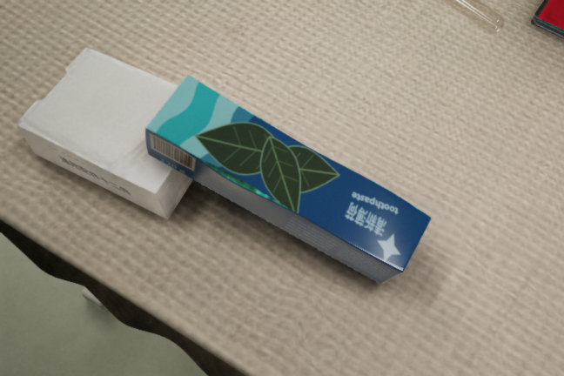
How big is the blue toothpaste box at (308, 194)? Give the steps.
Physical size ≈ 20.4 cm
Opposite edges: (159, 109), (412, 254)
Size in pixels = √((412 - 159)² + (254 - 109)²) = 292 px
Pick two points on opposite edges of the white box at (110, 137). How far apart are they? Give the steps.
Physical size ≈ 10.0 cm
Opposite edges: (90, 180), (144, 71)
Size in pixels = √((144 - 90)² + (180 - 71)²) = 122 px
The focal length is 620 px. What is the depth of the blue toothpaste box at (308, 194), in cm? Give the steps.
Distance from the camera = focal length · physical size / size in pixels = 620 · 20.4 / 292 = 43.3 cm
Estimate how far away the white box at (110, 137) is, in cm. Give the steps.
Distance from the camera = focal length · physical size / size in pixels = 620 · 10.0 / 122 = 50.8 cm
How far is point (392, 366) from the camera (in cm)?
44.1
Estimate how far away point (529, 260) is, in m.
0.49
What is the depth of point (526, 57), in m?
0.59
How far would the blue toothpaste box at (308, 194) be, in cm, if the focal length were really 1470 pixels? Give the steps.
Distance from the camera = focal length · physical size / size in pixels = 1470 · 20.4 / 292 = 102.7 cm
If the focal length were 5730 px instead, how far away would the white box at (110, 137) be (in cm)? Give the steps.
Distance from the camera = focal length · physical size / size in pixels = 5730 · 10.0 / 122 = 469.7 cm
